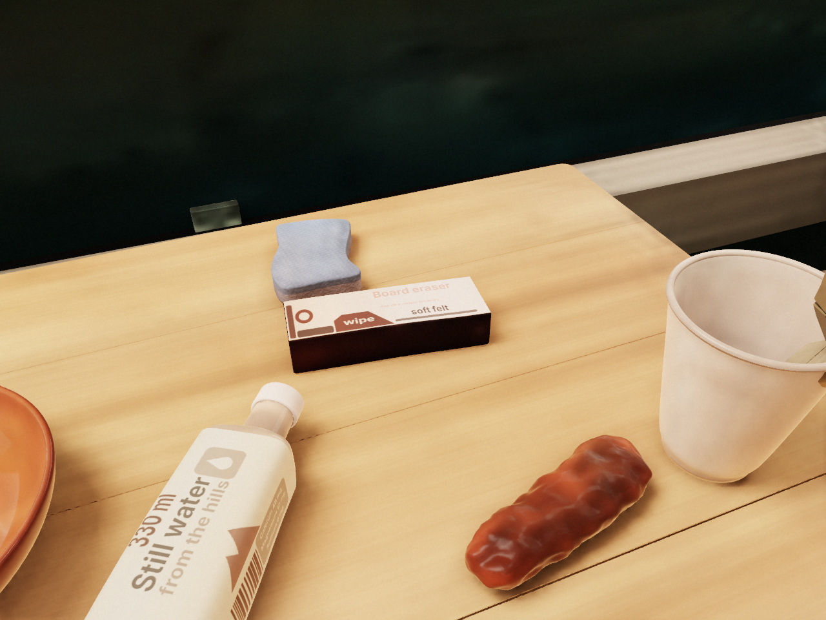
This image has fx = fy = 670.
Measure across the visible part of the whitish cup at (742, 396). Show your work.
True span ≈ 14.0 cm
Edge pixels: (738, 479), (750, 250)
Apparent span = sqrt((750 - 738)^2 + (479 - 250)^2) = 229 px
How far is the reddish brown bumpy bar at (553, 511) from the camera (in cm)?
37.4
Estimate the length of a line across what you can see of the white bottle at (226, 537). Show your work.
True span ≈ 6.8 cm
Edge pixels: (158, 497), (267, 561)
Apparent span = sqrt((267 - 158)^2 + (561 - 497)^2) = 126 px
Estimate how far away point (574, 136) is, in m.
0.951
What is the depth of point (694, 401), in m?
0.382
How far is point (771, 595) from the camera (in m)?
0.363
